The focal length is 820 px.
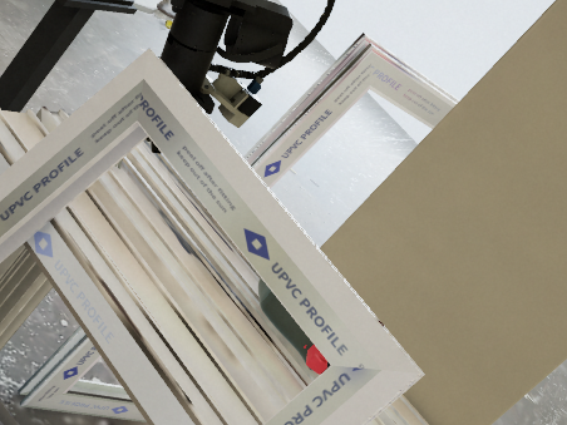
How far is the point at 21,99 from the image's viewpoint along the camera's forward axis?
1.49 metres

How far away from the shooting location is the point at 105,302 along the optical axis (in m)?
0.83

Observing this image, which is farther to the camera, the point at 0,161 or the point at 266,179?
the point at 266,179

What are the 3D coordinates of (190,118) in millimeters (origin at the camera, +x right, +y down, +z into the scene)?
(-91, -92, 808)

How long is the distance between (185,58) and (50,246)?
10.14 inches

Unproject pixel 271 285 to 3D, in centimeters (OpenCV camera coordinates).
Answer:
(-1.1, 6.6, 74.9)

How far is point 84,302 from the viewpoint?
0.84 metres

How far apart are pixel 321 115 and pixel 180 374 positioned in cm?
51.4

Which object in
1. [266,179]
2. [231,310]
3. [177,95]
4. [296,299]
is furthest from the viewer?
[266,179]

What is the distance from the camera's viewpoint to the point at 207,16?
0.92m

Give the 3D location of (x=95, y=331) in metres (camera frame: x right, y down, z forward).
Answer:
(-0.186, 0.118, 0.837)

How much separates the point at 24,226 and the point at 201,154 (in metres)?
0.21

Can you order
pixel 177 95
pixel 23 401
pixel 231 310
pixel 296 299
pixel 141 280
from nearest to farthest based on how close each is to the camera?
pixel 296 299, pixel 177 95, pixel 141 280, pixel 231 310, pixel 23 401

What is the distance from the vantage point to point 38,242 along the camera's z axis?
0.87 metres

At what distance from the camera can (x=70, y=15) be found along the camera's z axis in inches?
54.98

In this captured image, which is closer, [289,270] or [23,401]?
[289,270]

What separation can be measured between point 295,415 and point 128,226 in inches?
13.49

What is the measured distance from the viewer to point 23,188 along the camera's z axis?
838 millimetres

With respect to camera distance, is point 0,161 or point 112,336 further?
point 0,161

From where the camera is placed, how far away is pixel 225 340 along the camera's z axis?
0.90m

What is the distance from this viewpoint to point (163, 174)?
110.7 cm

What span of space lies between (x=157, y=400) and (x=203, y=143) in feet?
0.82

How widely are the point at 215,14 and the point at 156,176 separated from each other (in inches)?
10.25
